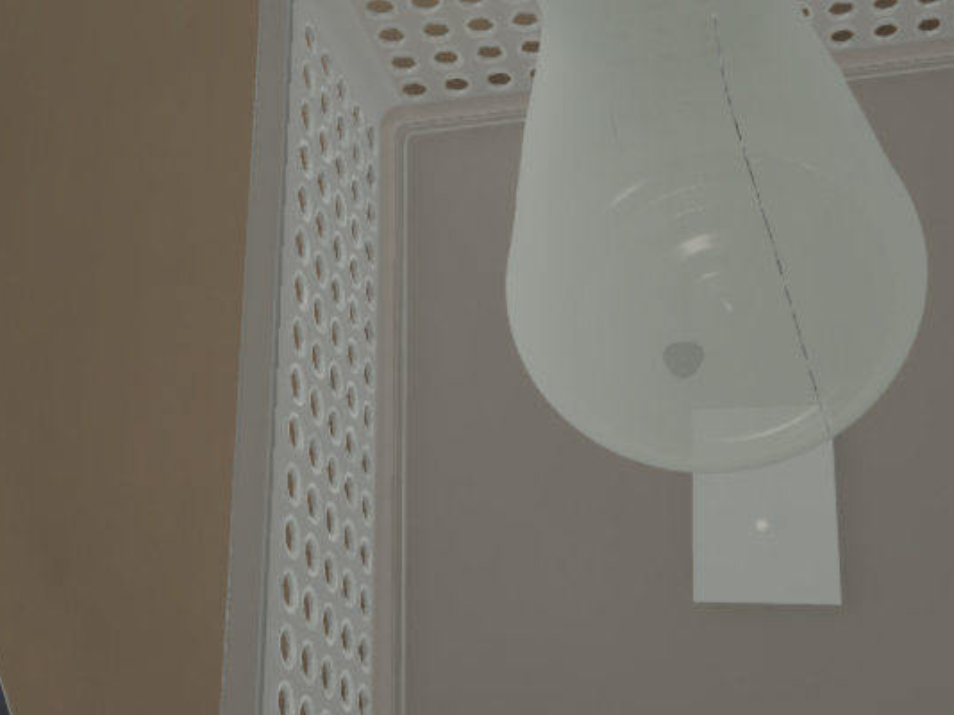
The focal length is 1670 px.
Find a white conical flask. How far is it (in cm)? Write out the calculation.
Location: (792, 260)
Edge pixels: (525, 124), (866, 119)
Size in the image = √((866 - 525)² + (124 - 119)²) = 341 px
True size ≈ 7.4 cm
Distance = focal length × true size / size in the image = 1670 × 7.4 / 341 = 36.2 cm
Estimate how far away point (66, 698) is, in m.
0.41
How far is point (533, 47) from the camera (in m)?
0.48
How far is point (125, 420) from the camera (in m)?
0.44
